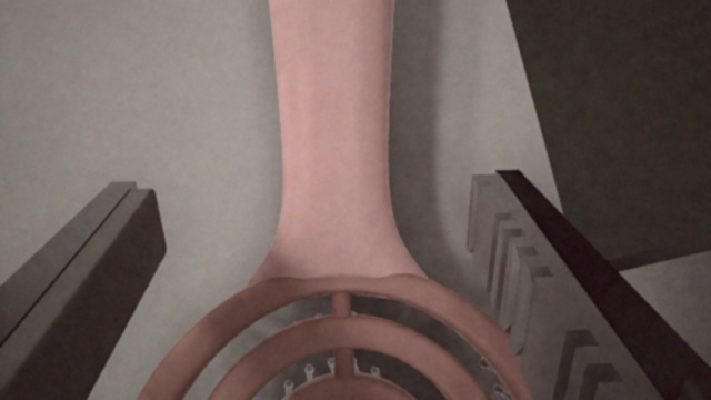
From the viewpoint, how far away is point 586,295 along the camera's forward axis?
50 mm

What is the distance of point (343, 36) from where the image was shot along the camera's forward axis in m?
0.09

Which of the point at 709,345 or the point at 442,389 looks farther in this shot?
the point at 709,345

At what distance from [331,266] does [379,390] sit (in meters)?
0.02

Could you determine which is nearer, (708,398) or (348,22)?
(708,398)

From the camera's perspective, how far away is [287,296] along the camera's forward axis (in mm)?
88

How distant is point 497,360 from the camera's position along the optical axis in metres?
0.08

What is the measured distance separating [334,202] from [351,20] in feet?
0.10

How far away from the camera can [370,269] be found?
90 millimetres

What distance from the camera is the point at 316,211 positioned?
0.09 meters

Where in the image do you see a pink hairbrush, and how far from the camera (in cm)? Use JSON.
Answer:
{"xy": [340, 59], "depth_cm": 9.1}

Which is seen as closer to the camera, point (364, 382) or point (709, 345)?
point (364, 382)

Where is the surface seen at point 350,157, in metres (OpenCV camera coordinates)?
(-0.001, -0.007, 0.090)

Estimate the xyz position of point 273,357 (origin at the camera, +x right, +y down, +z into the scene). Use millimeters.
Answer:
(-13, 25, 84)

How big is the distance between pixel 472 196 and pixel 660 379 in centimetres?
3.9

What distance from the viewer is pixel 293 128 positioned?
91mm

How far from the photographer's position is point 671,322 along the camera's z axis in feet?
1.43

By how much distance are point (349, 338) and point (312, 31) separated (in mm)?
53
